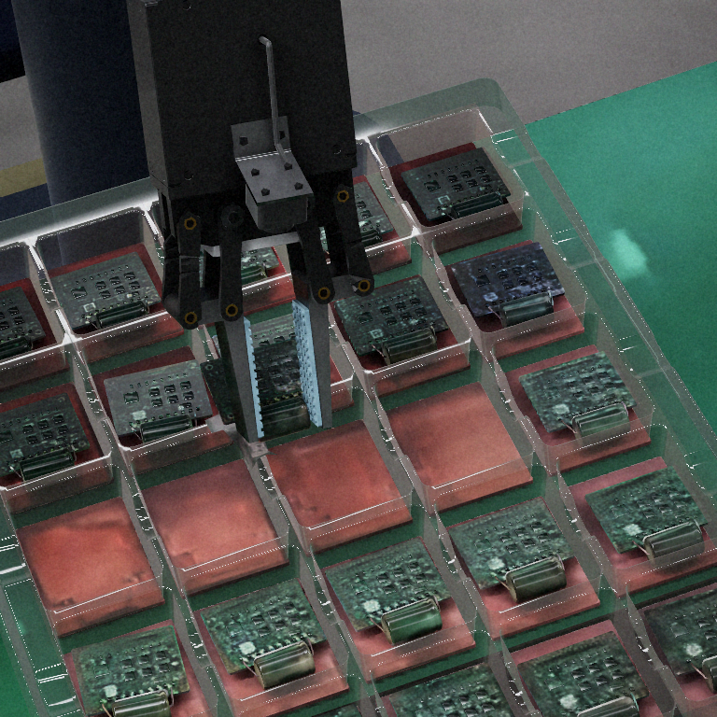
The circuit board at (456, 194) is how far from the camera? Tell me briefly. About 1.62 metres.
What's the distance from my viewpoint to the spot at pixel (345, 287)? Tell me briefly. 1.39 metres or so.
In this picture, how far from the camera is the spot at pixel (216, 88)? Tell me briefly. Around 1.34 metres.
